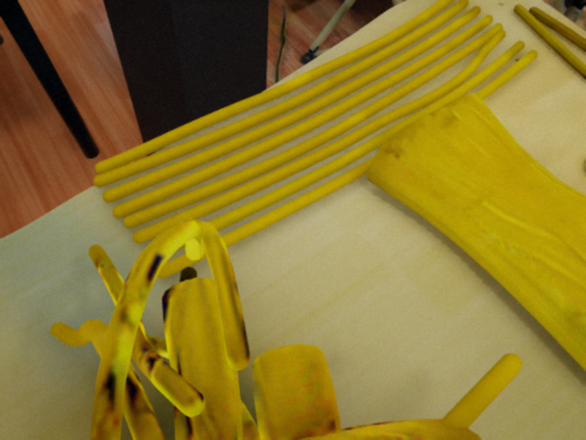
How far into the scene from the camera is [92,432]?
0.117 metres

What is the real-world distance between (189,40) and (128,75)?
18.1 cm

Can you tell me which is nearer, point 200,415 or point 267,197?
point 200,415

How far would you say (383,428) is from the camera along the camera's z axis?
14.4cm

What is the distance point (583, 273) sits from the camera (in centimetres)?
24.1

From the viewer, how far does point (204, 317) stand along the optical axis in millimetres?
147

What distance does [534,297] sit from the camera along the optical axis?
9.76 inches

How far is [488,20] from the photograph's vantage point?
1.256ft

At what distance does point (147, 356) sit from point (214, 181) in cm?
15.6

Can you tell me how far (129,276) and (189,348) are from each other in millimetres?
28

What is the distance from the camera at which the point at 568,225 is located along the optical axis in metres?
0.255

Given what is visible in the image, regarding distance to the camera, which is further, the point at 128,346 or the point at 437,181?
the point at 437,181

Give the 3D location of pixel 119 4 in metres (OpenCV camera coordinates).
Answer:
(-0.199, -0.248, 0.593)

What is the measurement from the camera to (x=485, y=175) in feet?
0.896

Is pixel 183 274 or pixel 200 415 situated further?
pixel 183 274

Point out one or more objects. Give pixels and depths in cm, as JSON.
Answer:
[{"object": "thin yellow rods", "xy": [328, 186], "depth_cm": 29.4}, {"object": "thin yellow rod", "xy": [132, 205], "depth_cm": 28.0}]

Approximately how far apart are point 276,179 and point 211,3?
340 millimetres

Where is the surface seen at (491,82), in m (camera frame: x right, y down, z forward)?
(0.134, -0.092, 0.348)
